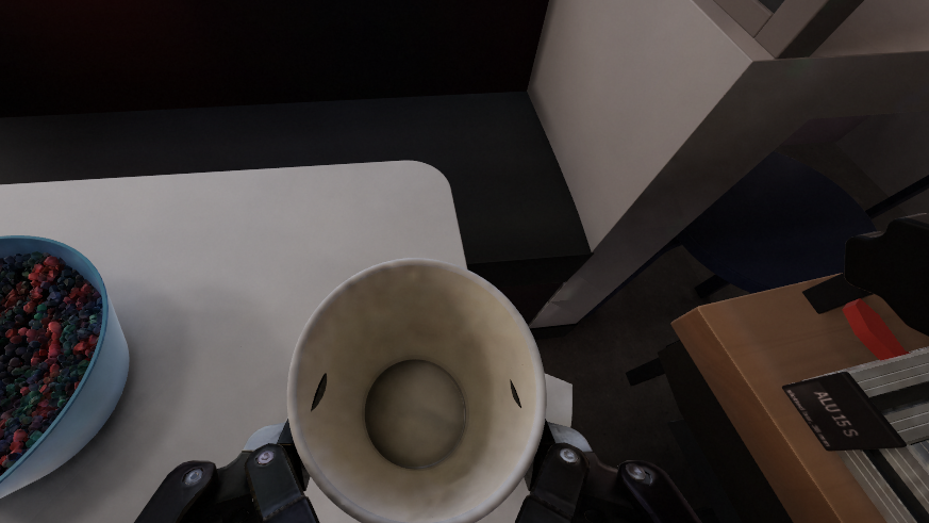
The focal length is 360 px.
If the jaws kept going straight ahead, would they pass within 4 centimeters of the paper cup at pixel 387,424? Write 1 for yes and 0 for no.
0
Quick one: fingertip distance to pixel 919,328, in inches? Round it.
11 inches
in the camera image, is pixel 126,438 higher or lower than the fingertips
lower
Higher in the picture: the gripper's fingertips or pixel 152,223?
pixel 152,223
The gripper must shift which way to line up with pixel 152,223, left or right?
left
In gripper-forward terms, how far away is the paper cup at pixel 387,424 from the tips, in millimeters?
30 millimeters
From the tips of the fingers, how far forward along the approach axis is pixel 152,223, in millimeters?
189 millimeters
